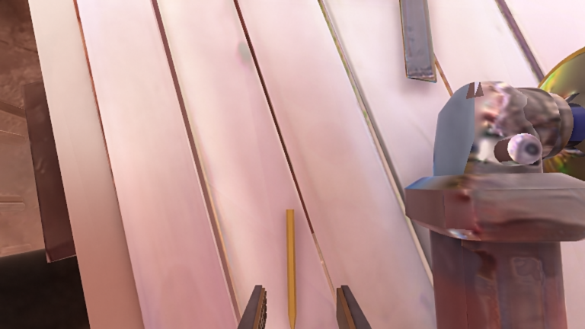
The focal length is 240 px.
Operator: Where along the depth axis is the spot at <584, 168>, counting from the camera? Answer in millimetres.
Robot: Approx. 150 mm.
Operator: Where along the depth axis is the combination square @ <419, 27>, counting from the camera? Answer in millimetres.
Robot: Approx. 210 mm.
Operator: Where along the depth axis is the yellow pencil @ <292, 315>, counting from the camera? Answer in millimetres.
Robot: Approx. 176 mm.
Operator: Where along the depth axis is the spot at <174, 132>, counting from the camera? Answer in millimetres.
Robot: Approx. 210 mm.
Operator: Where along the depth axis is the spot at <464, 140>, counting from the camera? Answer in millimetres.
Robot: Approx. 141 mm.
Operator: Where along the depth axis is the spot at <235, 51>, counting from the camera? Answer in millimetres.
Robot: Approx. 217 mm.
